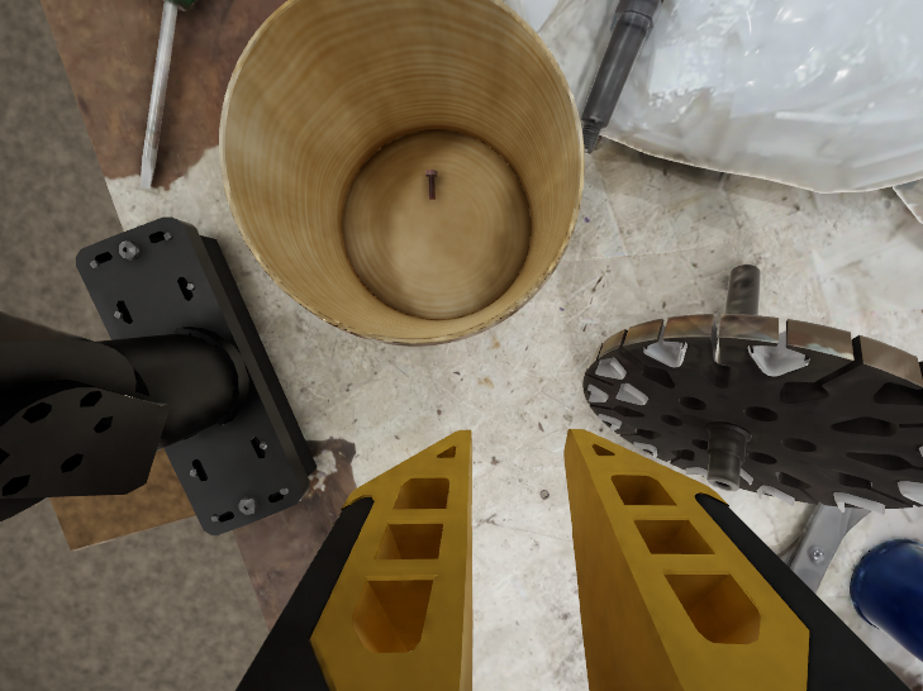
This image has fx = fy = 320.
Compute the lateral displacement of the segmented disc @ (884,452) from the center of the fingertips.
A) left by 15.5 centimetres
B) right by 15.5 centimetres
B) right by 15.5 centimetres
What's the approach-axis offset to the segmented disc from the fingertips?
1.8 centimetres
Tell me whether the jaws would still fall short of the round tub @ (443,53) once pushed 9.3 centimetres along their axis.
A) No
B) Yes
B) Yes
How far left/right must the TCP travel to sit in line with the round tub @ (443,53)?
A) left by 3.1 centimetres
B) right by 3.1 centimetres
A) left by 3.1 centimetres
